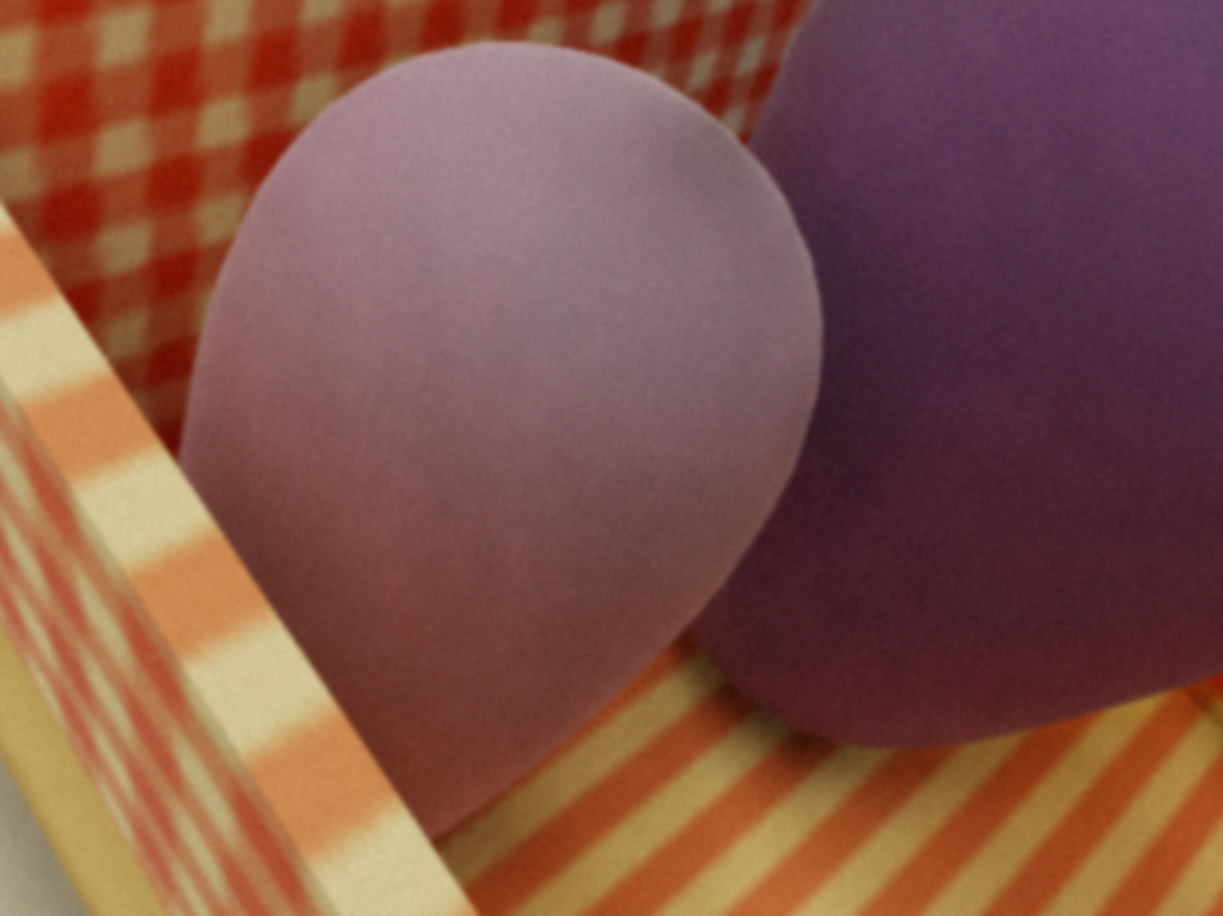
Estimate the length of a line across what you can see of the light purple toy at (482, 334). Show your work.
Physical size ≈ 4.3 cm
Edges: (329, 107), (682, 632)
Size in pixels = √((682 - 329)² + (632 - 107)²) = 633 px
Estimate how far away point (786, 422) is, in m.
0.091
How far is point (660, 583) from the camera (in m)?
0.091
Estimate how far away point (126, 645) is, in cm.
7.1
